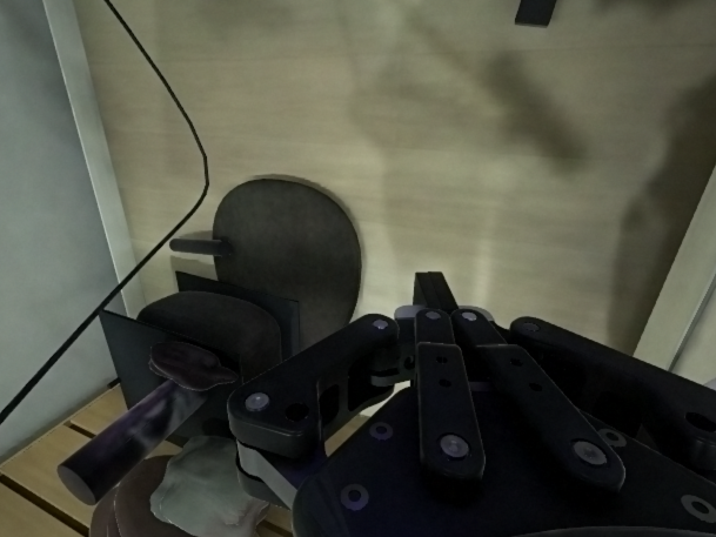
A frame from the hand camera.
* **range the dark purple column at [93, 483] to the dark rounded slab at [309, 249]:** 78.7 cm
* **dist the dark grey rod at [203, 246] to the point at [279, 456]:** 132.0 cm
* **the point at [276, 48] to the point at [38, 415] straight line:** 164.0 cm
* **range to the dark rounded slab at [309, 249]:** 116.5 cm
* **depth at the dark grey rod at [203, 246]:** 128.3 cm
